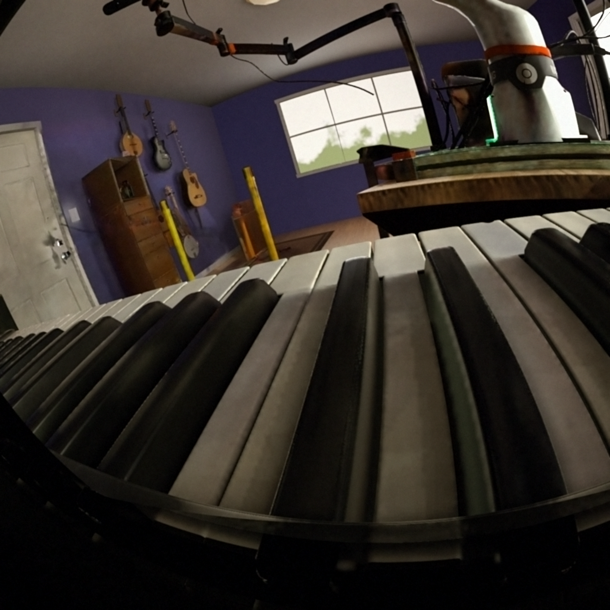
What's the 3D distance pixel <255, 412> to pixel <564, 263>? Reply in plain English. As the crow flies, pixel <255, 412> to pixel <564, 263> is 93 mm.
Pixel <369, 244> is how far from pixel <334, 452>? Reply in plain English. The estimated distance from pixel <369, 244> to pixel <334, 452> is 127 mm.
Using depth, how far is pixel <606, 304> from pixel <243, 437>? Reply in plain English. The 3D distance between pixel <606, 304> and pixel <243, 437> comes to 88 mm.
